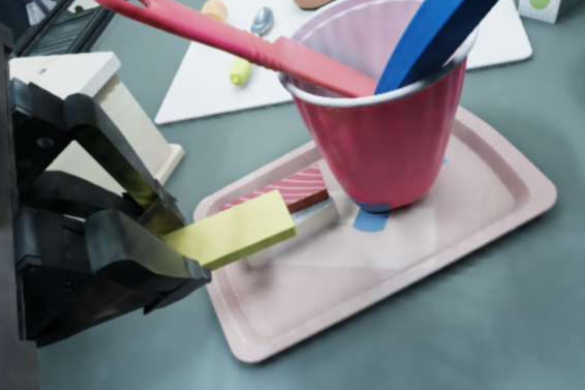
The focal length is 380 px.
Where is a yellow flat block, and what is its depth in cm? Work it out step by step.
Pixel: (218, 247)
Edges: (220, 213), (239, 259)
Span in pixels = sqrt((239 - 220)**2 + (259 - 213)**2) = 50 px
True span ~ 2.6 cm
Depth = focal length * true span / span in pixels = 380 * 2.6 / 50 = 19.8 cm
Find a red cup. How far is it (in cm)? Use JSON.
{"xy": [379, 157], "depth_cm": 19.9}
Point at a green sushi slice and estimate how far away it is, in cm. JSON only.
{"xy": [539, 3], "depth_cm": 31.7}
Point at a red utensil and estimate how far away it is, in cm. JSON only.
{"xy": [171, 13], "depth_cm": 14.5}
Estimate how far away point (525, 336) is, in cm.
19.5
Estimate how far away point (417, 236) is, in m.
0.243
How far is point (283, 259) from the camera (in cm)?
26.5
